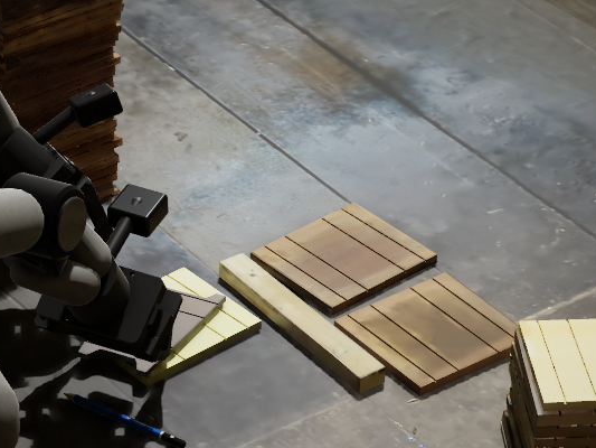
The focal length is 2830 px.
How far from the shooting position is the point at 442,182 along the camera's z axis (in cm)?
285.1

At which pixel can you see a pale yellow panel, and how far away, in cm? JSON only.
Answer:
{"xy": [227, 328], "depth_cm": 261.5}

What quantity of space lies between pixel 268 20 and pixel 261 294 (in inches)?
21.47

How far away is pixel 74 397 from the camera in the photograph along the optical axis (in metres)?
2.527

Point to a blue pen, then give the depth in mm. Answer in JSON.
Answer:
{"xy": [162, 437], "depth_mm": 2484}

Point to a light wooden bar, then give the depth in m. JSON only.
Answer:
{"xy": [238, 277], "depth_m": 2.673}

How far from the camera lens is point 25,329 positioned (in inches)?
103.22

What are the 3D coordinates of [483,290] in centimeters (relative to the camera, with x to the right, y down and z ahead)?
(17.7, 6.3, 269.4)

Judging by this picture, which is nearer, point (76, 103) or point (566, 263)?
point (76, 103)

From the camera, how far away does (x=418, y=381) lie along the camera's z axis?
8.380 feet

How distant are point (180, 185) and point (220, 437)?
40.9 cm

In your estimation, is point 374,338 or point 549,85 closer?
point 374,338

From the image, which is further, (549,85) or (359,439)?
(549,85)

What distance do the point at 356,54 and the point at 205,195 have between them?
1.064 feet

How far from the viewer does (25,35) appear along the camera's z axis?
2.654 metres

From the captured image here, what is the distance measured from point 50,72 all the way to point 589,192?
559 millimetres

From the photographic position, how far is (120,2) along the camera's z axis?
2.717 m

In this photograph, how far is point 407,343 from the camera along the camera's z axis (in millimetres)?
2602

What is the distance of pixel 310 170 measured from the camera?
2.862m

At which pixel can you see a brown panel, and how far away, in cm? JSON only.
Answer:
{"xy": [336, 252], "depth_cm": 272.4}

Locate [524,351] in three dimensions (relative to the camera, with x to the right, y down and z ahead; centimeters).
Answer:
(18.6, 10.4, 231.5)
